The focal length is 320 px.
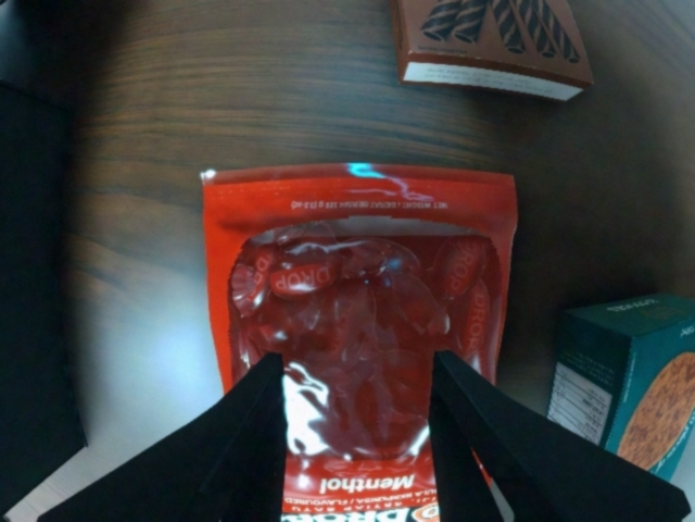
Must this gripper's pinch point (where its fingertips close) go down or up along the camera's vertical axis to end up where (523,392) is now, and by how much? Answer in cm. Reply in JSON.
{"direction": "down", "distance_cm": 2.5}

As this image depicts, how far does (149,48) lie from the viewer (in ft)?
0.342

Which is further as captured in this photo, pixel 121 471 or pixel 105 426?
pixel 105 426

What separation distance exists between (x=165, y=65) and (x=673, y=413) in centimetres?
26.2

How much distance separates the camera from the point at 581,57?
0.262 feet

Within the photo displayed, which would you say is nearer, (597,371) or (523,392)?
(597,371)

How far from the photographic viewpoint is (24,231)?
88 millimetres

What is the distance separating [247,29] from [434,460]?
169mm

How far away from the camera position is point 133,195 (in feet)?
0.358

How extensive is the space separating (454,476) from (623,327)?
0.241ft

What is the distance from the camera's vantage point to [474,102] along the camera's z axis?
0.347ft

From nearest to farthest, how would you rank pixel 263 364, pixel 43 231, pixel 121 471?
pixel 121 471 → pixel 263 364 → pixel 43 231

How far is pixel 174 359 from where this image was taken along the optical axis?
0.373 feet

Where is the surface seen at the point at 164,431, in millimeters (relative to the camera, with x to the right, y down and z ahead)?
(-85, 79, 116)

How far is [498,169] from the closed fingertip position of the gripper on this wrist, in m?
0.085

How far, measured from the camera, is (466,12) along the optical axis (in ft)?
0.262

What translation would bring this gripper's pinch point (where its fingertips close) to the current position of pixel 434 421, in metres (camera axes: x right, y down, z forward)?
(0.021, 0.014, -0.015)

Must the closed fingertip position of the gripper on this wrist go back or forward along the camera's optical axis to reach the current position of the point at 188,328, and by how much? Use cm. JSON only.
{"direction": "forward", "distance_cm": 1.8}

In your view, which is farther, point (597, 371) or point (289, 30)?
point (289, 30)

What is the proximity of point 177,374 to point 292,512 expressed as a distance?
0.072m

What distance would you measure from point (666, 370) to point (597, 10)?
18.5 cm

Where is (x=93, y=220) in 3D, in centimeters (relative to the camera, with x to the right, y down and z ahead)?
(-11.3, -1.8, 11.0)

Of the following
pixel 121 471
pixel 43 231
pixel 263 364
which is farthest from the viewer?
pixel 43 231

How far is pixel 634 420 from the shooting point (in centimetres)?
7.0

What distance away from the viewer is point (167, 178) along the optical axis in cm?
10.9

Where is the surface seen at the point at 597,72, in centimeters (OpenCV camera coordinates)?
(12.3, -9.2, 10.3)

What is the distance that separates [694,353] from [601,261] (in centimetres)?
6.1
